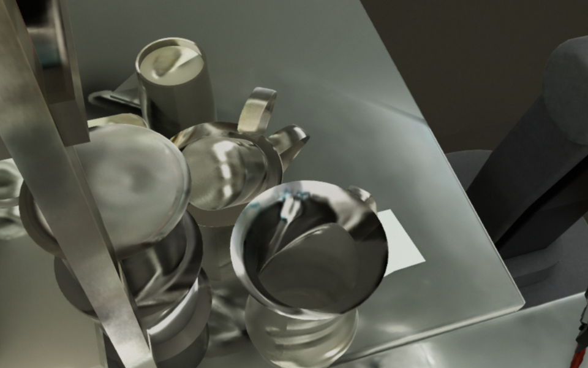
Identify whichever of the dried red chili seen at <577, 356> and the spot at pixel <528, 145> lies farther from the camera.
Answer: spot at pixel <528, 145>
depth of the spot at pixel <486, 202>
Measure in centimetres. Digits only.
Answer: 119.0
which one is more distant the spot at pixel <343, 261> or the spot at pixel <128, 270>
Answer: spot at pixel <343, 261>
What's the range from the camera to the steel pot seen at <338, 256> (centimetres)? Digits only.
Answer: 63.2
Looking at this photo, what's the depth of the spot at pixel <332, 295> (centimetres)? Digits only.
Answer: 71.7
In this image, which is closer: the spot at pixel <278, 181> or the spot at pixel <152, 245>?
Answer: spot at pixel <152, 245>
Please give distance of the spot at pixel <128, 270> from the dried red chili seen at <577, 356>. Measure in centimetres. Digits only.
Answer: 50.5
